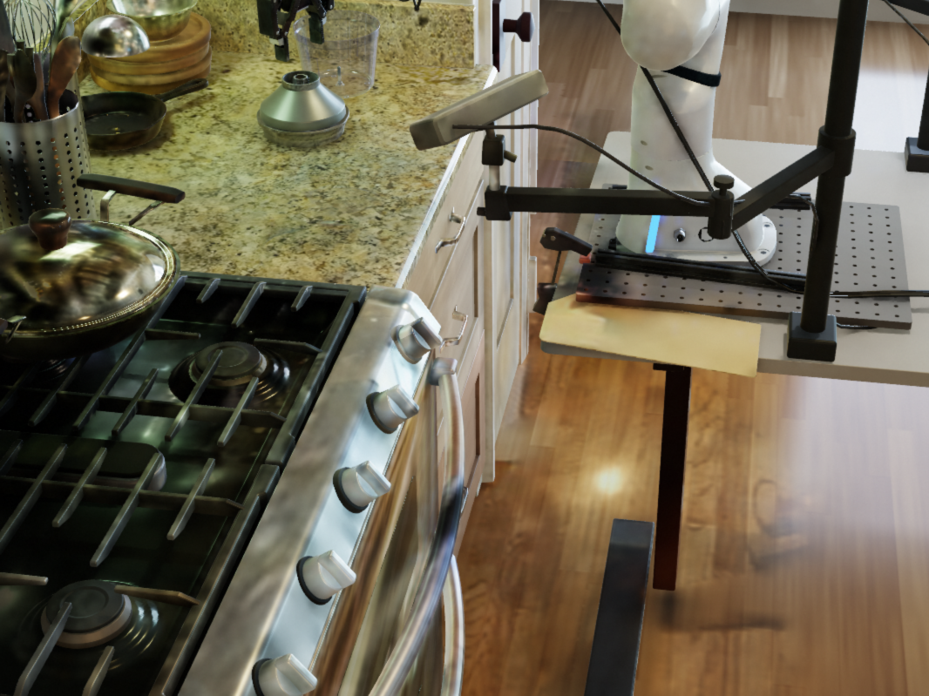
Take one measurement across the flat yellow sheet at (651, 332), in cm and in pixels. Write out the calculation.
Actual size ≈ 28.1 cm
Edge pixels: (544, 314), (758, 351)
Apparent size = √((758 - 544)² + (351 - 314)²) = 217 px
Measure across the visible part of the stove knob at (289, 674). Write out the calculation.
Actual size ≈ 4.7 cm
Edge pixels: (259, 674), (312, 674)
Apparent size = 312 - 259 = 53 px
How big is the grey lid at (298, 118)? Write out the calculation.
Actual size ≈ 11.5 cm
Edge pixels: (274, 143), (328, 88)
Apparent size = √((328 - 274)² + (143 - 88)²) = 77 px
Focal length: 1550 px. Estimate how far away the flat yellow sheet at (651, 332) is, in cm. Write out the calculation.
Depth = focal length × actual size / apparent size = 1550 × 28.1 / 217 = 200.7 cm
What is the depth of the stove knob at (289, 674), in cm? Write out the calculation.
Depth = focal length × actual size / apparent size = 1550 × 4.7 / 53 = 137.5 cm
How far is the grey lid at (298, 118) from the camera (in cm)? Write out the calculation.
Depth = focal length × actual size / apparent size = 1550 × 11.5 / 77 = 231.5 cm
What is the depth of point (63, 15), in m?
2.108
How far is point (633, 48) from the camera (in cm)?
192.3
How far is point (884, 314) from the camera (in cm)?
201.5
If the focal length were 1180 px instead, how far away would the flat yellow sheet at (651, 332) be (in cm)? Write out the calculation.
Depth = focal length × actual size / apparent size = 1180 × 28.1 / 217 = 152.8 cm
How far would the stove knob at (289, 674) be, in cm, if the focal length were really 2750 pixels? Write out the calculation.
Depth = focal length × actual size / apparent size = 2750 × 4.7 / 53 = 243.9 cm
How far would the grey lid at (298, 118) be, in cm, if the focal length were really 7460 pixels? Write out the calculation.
Depth = focal length × actual size / apparent size = 7460 × 11.5 / 77 = 1114.2 cm
